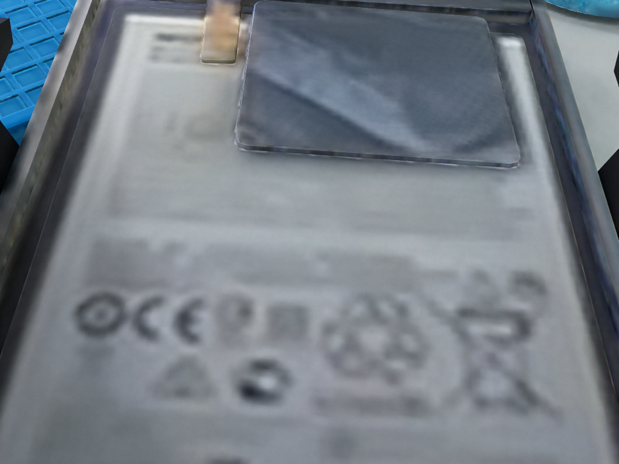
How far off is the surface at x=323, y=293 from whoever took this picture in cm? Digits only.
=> 7.8
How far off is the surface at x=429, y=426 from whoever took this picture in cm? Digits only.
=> 6.9
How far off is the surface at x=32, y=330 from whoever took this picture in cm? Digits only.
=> 7.4
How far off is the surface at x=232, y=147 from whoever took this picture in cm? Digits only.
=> 9.2
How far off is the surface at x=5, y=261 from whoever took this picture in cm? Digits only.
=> 8.1
